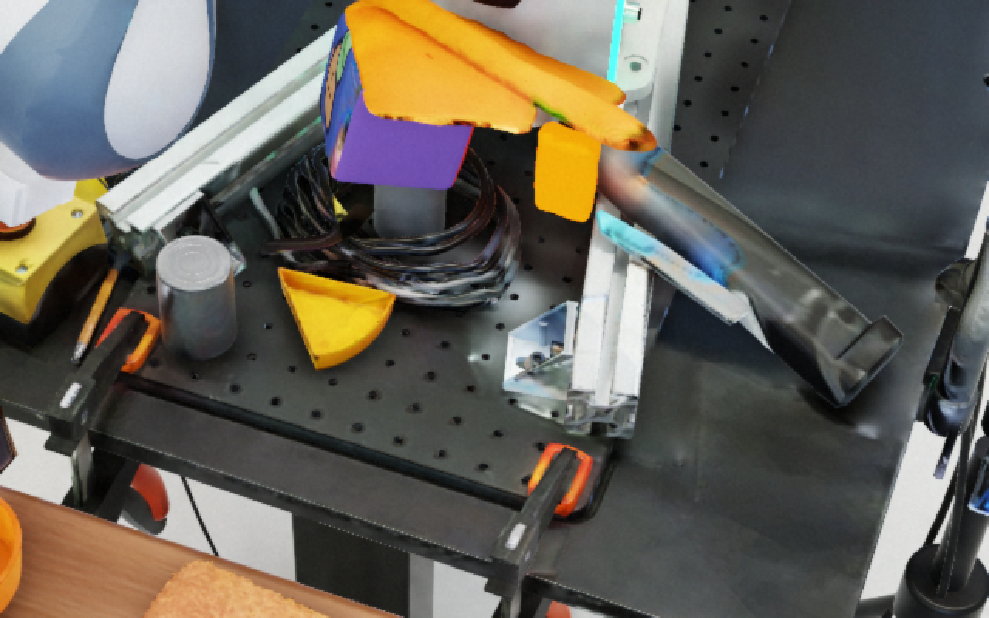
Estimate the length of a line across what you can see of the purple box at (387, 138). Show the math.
Actual size: about 9.6 cm
Edges: (322, 76), (443, 190)
Size in the image = sqrt((443 - 322)^2 + (190 - 76)^2) = 166 px
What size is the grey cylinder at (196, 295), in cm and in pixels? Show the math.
Actual size: about 7.4 cm
Edges: (192, 236), (201, 361)
Size in the image = sqrt((201 - 192)^2 + (361 - 236)^2) = 125 px
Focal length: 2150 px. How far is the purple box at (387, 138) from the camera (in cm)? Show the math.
Distance = focal length * actual size / size in the image = 2150 * 9.6 / 166 = 124.3 cm
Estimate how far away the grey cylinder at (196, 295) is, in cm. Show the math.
Distance = focal length * actual size / size in the image = 2150 * 7.4 / 125 = 127.3 cm
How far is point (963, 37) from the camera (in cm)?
147.9
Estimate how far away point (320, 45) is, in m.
1.37
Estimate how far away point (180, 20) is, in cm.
84.2
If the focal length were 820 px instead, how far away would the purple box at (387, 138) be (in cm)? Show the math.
Distance = focal length * actual size / size in the image = 820 * 9.6 / 166 = 47.4 cm
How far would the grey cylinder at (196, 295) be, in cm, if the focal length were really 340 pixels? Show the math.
Distance = focal length * actual size / size in the image = 340 * 7.4 / 125 = 20.1 cm
